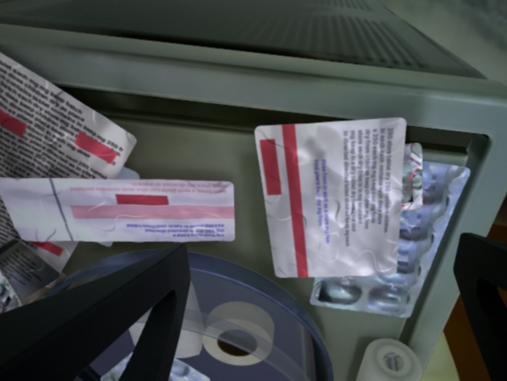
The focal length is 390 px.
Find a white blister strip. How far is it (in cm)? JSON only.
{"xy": [85, 202], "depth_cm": 20.2}
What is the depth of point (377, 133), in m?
0.176
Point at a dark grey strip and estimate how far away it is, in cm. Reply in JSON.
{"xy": [26, 263], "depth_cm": 22.8}
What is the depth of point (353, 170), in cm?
18.6
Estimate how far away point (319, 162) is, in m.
0.184
